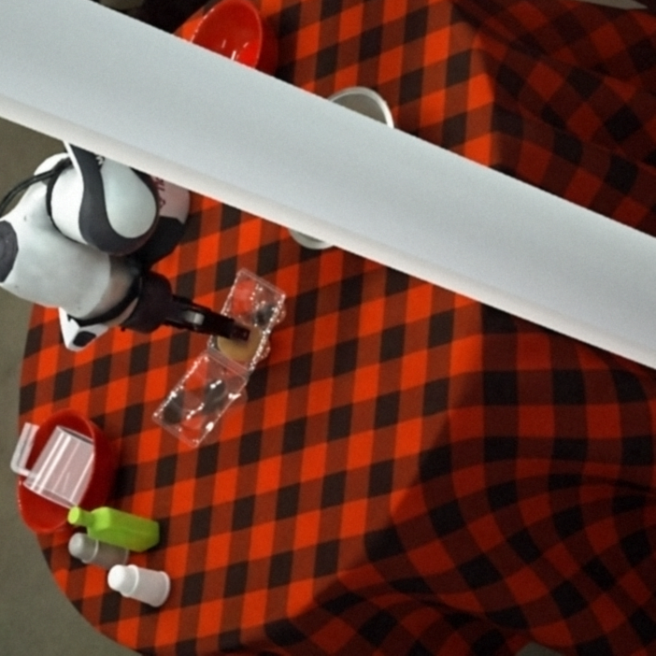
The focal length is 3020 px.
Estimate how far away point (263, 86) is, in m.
1.735
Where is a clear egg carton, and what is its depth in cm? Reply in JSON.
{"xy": [200, 415], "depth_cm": 370.1}
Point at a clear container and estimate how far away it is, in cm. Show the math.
Position in the image: (67, 478)
Edge pixels: (41, 495), (66, 428)
Size in pixels = √((66 − 41)² + (495 − 428)²) = 72 px
Real size ≈ 9.4 cm
Depth = focal length × real size ÷ size in pixels = 3020 × 9.4 ÷ 72 = 394.3 cm
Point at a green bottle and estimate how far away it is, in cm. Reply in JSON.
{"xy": [99, 525], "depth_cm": 367.3}
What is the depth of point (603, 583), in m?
3.572
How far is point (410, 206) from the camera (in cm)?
180.1
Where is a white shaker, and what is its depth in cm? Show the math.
Position in the image: (121, 581)
Edge pixels: (109, 572), (169, 592)
Size in pixels = √((169 − 109)² + (592 − 572)²) = 63 px
Real size ≈ 7.8 cm
Depth = focal length × real size ÷ size in pixels = 3020 × 7.8 ÷ 63 = 373.9 cm
